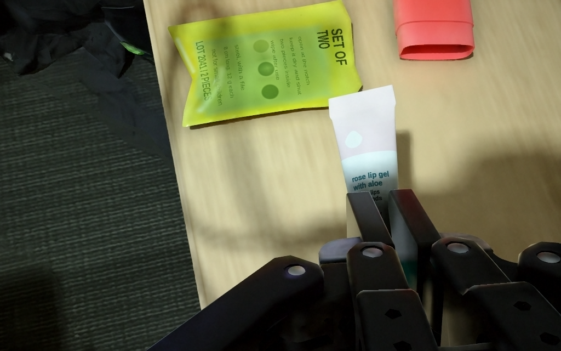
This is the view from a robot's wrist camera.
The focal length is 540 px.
Could you estimate how far the yellow packet located at <239, 60> is from the camera? Reply in plain English.
=> Depth: 29.0 centimeters.
Point <131, 320> is how far from the yellow packet located at <239, 60>? Reply in plain English.
=> ~81.1 centimeters
Quick one: depth of point <277, 0>? Reply in plain English.
=> 31.5 centimeters.
Which has the lower depth value, point <256, 65> or point <162, 244>? Reply in plain English.
=> That would be point <256, 65>.
